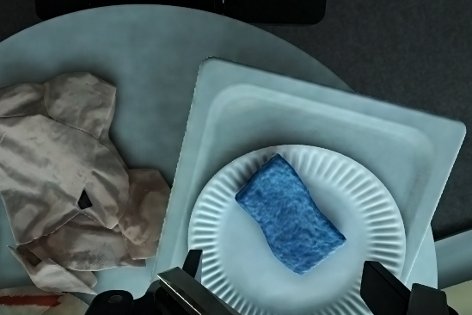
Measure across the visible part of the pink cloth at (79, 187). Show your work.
Actual size ~ 30.6 cm
Endpoints: (49, 81), (103, 269)
Size in the image = sqrt((103 - 49)**2 + (269 - 81)**2) = 196 px
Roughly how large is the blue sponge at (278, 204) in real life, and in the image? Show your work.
Actual size ~ 11.3 cm
Endpoints: (254, 173), (321, 261)
Size in the image = sqrt((321 - 254)**2 + (261 - 173)**2) = 111 px
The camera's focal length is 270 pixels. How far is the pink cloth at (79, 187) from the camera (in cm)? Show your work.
Distance = focal length * actual size / size in the image = 270 * 30.6 / 196 = 42.2 cm
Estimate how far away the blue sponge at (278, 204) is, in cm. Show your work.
Distance = focal length * actual size / size in the image = 270 * 11.3 / 111 = 27.5 cm
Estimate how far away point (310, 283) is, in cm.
30.2
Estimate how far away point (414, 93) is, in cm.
110.7
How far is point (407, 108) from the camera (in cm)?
26.1
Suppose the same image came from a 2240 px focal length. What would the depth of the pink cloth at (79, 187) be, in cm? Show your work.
Distance = focal length * actual size / size in the image = 2240 * 30.6 / 196 = 349.7 cm
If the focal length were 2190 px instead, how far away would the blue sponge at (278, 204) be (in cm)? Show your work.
Distance = focal length * actual size / size in the image = 2190 * 11.3 / 111 = 222.9 cm
